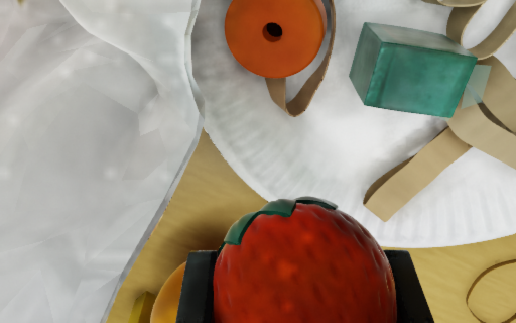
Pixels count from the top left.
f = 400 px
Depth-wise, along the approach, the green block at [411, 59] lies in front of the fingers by 7 centimeters.
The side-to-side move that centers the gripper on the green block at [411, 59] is 4 centimeters to the right.
